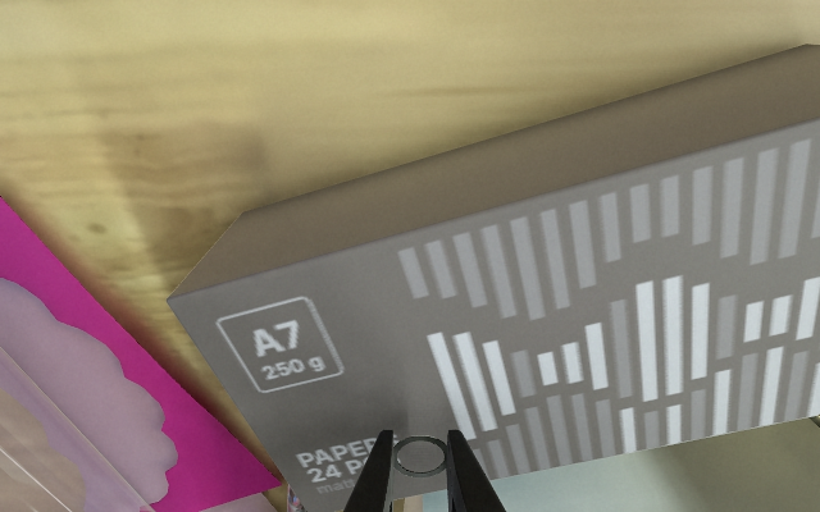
To center on the magenta card sheet at pixel (232, 472), the arm must translate left.
Along where the gripper points, the separation between its tips and the magenta card sheet at pixel (232, 472) is 0.066 metres.
